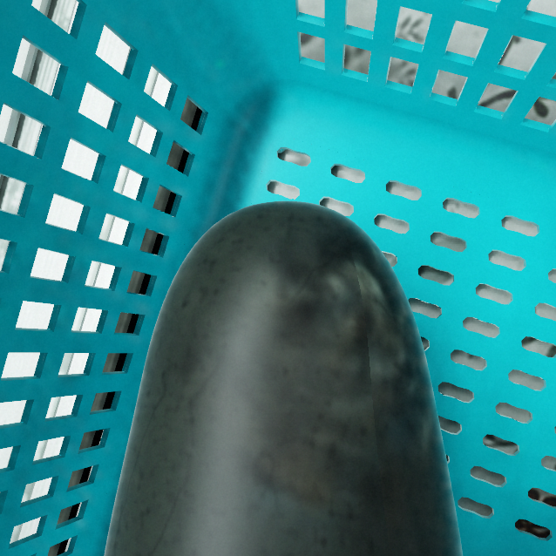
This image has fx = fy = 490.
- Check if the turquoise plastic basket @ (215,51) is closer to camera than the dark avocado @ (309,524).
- Nope.
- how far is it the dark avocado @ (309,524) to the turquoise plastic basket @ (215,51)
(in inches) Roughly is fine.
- 4 in.
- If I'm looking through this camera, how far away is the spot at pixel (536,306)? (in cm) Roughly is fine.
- 13 cm.
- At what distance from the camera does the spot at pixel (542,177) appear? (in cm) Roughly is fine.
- 13 cm.
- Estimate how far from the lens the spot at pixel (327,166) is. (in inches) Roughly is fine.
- 5 in.
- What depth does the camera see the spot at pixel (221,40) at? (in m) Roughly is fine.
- 0.12 m.
